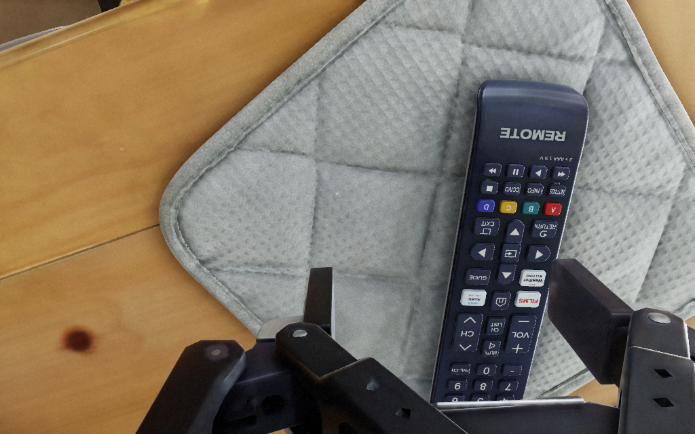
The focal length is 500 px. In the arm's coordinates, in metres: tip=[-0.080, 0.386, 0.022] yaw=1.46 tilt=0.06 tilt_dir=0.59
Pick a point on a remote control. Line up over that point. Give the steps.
Remote control: pixel (498, 228)
Going straight down, the gripper lands at: (411, 225)
Gap right in the image ≈ 0.032 m
Gap up in the image ≈ 0.006 m
Image right, in the arm's axes = (cos(yaw), sin(yaw)) = (cos(1.46), sin(1.46)) = (0.111, 0.994)
Image up, in the arm's axes = (-sin(yaw), cos(yaw)) = (-0.994, 0.111)
Move = gap right × image right + gap up × image up = 0.032 × (0.111, 0.994) + 0.006 × (-0.994, 0.111) = (-0.002, 0.032) m
Target = tip + move = (-0.080, 0.386) + (-0.002, 0.032) = (-0.082, 0.418) m
Distance to move = √((-0.002)² + 0.032²) = 0.032 m
Lined up to begin with (within 0.02 m)? 0.032 ≥ 0.02, so no
